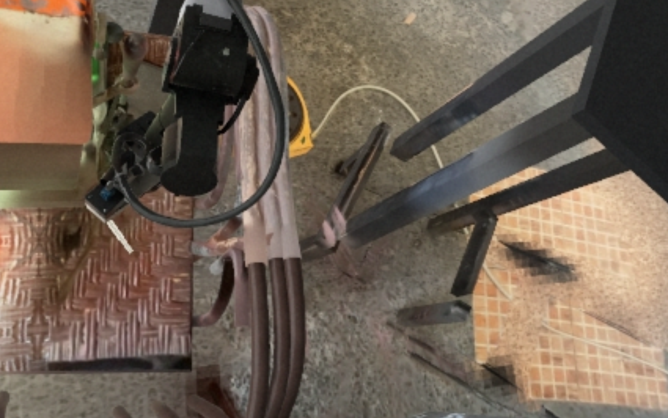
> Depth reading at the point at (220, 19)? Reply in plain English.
It's about 61.2cm away.
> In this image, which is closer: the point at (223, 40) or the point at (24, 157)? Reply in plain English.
The point at (223, 40) is closer to the camera.
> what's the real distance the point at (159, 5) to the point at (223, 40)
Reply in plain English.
73.1cm
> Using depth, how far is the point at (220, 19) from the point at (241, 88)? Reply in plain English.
Somewhere around 7.3cm.
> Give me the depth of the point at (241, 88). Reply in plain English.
I'd estimate 64.3cm.
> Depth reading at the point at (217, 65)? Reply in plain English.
It's roughly 60.6cm from the lens.
